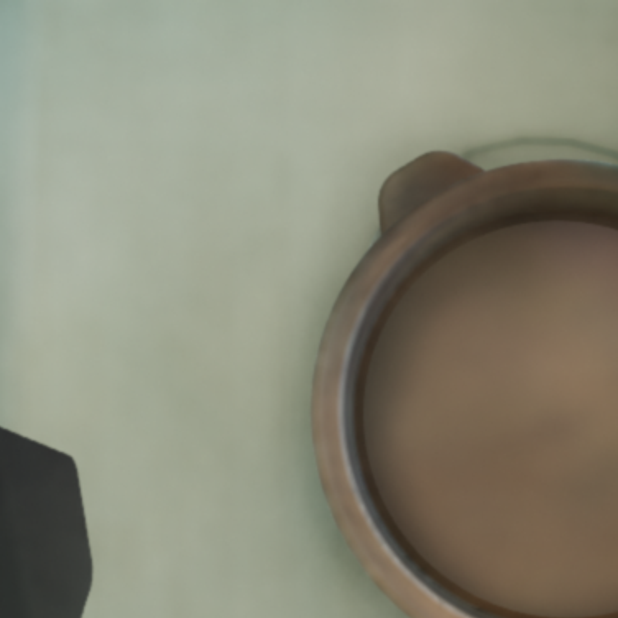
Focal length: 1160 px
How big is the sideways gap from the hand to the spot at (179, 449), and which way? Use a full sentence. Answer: The left-right offset of the spot at (179, 449) with respect to the end effector is 4.6 centimeters to the left.
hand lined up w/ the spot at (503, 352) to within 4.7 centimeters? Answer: yes
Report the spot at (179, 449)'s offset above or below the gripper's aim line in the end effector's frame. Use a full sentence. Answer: For the arm to point straight at the spot at (179, 449), its up/down shift in the gripper frame is 4.9 centimeters down.
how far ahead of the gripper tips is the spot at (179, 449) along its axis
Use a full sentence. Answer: The approach-axis offset between the TCP and the spot at (179, 449) is 7.7 centimeters.
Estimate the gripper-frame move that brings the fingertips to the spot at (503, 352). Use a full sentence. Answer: Using the gripper's own axes, the move from the fingertips to the spot at (503, 352) is 0.1 centimeters to the right, 2.4 centimeters down and 6.4 centimeters forward.
